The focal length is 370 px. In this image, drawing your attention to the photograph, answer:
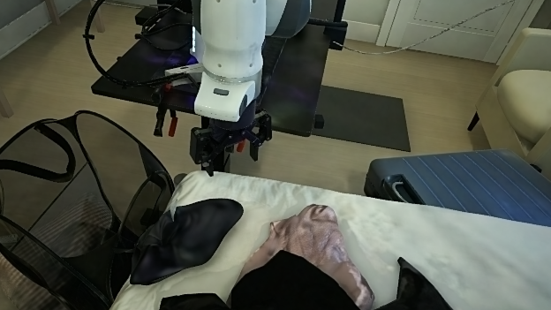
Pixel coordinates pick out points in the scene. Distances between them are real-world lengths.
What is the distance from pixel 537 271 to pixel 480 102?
155.6 cm

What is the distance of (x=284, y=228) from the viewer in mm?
787

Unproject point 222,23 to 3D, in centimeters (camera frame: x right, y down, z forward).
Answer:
(-6.7, -16.5, 46.9)

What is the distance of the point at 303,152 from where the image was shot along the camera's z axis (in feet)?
6.505

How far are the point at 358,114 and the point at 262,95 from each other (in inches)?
54.07

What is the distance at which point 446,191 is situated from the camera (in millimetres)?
1340

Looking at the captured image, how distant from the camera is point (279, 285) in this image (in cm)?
61.3

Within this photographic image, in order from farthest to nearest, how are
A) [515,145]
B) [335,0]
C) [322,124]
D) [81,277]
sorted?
[515,145], [335,0], [322,124], [81,277]

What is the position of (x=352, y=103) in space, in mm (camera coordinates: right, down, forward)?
(484, -321, 2342)

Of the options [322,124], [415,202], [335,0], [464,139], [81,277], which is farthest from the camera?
[464,139]

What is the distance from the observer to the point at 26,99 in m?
2.066

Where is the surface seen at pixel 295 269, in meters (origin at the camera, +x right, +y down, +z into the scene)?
(0.034, 0.196, 0.630)

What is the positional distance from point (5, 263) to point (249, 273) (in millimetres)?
1166

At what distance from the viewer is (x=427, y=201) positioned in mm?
1290

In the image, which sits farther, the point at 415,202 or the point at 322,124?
the point at 415,202

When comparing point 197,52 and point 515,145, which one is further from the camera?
point 515,145

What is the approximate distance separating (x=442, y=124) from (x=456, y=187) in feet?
3.421

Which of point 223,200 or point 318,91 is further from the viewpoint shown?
point 318,91

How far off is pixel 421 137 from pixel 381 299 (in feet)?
5.397

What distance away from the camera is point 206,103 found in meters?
0.510

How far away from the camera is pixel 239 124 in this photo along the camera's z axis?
58.8cm

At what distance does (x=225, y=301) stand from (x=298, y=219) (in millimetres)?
223

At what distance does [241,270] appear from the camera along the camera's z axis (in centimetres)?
72.5
